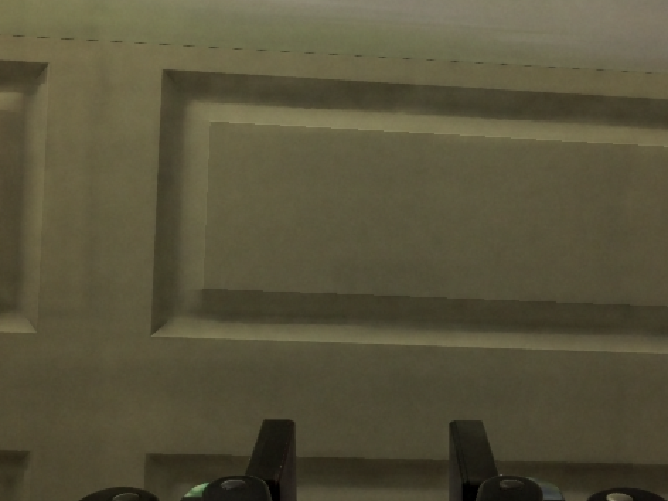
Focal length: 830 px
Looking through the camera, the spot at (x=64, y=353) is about 30 inches away.
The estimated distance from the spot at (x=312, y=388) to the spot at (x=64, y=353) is 9 inches.
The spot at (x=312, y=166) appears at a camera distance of 30 inches.
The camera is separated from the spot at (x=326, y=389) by 30 inches.
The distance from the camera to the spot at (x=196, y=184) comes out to 30 inches.
